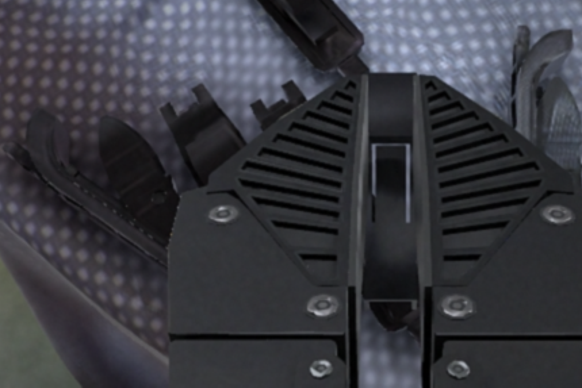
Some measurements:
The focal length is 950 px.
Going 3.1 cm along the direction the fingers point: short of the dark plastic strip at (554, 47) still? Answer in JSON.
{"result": true}
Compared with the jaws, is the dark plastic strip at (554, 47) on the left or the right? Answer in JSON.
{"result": "right"}
